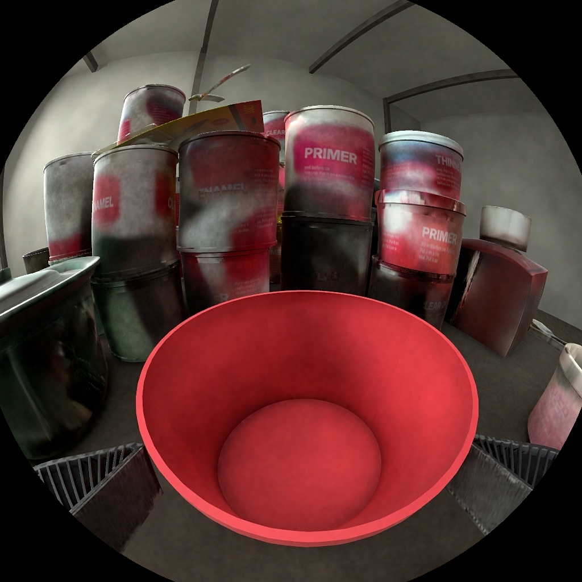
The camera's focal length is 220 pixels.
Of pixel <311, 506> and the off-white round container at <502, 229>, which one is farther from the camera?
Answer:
the off-white round container at <502, 229>
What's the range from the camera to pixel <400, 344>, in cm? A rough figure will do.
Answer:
9 centimetres
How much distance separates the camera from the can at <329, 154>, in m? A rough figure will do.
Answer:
0.17 metres
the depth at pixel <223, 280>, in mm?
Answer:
187 millimetres
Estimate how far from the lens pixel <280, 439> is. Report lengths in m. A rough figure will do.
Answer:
0.11 metres
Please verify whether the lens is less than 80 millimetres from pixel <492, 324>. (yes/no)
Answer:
no
